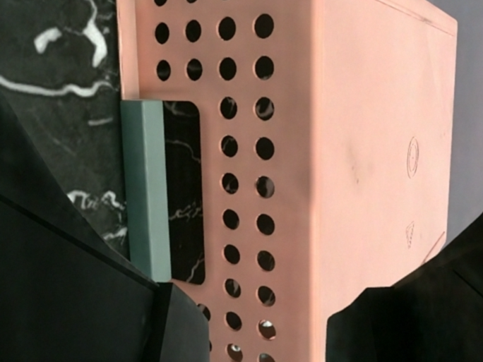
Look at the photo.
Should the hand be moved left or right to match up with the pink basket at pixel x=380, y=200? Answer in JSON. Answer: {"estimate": "right"}
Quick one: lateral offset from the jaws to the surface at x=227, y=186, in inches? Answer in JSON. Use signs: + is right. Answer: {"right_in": -1.0}
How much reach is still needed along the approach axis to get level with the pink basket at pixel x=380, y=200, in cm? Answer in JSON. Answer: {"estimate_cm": 12.6}
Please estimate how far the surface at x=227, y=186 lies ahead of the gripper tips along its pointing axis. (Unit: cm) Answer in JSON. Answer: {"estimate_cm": 15.5}
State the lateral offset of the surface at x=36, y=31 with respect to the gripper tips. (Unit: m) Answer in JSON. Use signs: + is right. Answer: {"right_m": -0.082}
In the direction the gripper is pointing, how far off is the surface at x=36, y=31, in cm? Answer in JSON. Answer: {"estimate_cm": 7.4}
